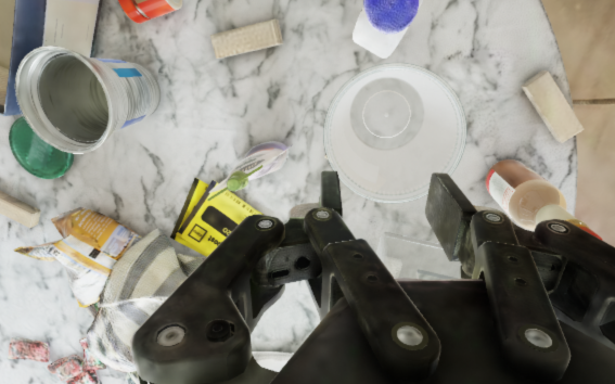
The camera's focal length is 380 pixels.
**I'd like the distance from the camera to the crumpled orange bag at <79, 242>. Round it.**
Its depth is about 19 inches.

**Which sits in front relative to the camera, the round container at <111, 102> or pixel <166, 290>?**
The round container at <111, 102> is nearer the lens.

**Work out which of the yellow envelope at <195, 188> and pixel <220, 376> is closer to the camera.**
Going with pixel <220, 376>.

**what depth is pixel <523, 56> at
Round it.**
That's 16 inches.

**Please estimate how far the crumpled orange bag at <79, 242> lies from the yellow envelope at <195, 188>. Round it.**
I'd say 6 inches.

